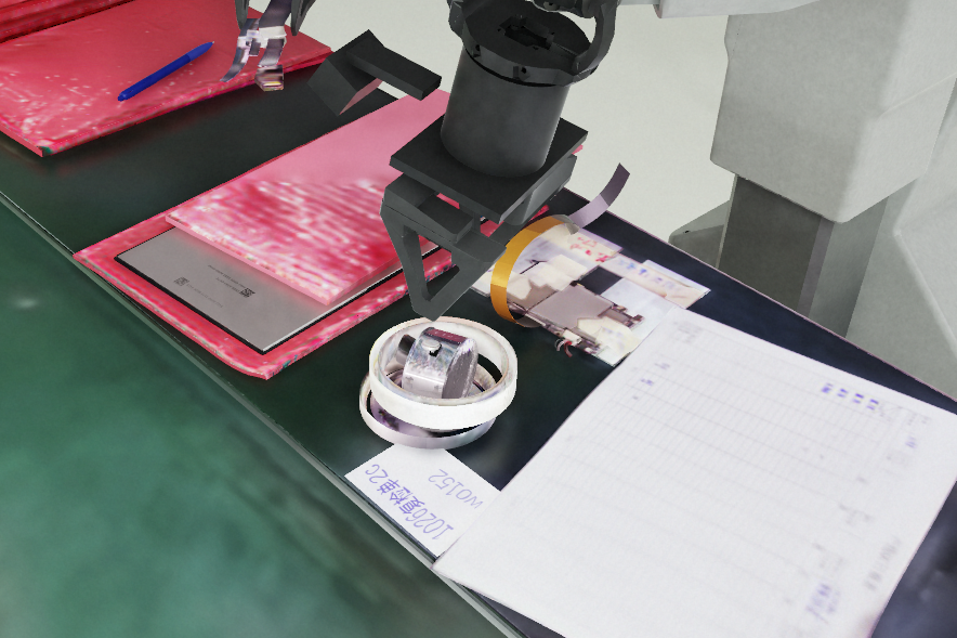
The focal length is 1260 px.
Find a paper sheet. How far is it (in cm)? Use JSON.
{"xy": [762, 502], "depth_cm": 72.1}
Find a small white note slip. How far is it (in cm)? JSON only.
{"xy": [443, 512], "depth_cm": 71.2}
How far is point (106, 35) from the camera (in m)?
1.150
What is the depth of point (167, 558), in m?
0.696
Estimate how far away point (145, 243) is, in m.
0.904
